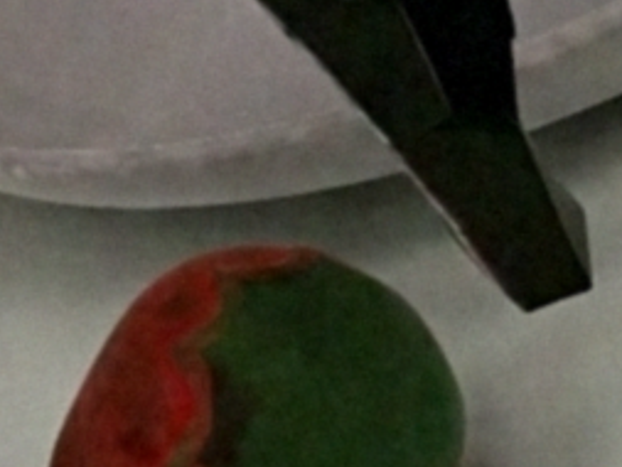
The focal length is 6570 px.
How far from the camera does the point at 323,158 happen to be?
2.231 feet

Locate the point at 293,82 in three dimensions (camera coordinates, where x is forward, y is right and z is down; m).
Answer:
(0.711, -0.002, -0.016)

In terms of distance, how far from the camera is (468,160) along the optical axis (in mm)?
608

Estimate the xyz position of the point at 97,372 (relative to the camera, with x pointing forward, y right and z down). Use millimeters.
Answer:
(635, -21, 13)

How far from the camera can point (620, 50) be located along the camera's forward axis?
661 millimetres

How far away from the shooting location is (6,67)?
2.457 ft

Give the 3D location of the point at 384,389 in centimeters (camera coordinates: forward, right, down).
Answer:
(63.0, 0.7, 1.5)

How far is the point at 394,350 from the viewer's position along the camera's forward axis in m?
0.633

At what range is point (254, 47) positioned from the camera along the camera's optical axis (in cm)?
72.0

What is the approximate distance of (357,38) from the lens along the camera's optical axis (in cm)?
59.6

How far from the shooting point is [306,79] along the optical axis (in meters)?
0.710

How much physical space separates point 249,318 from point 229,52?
0.101 metres

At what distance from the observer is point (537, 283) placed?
24.33 inches
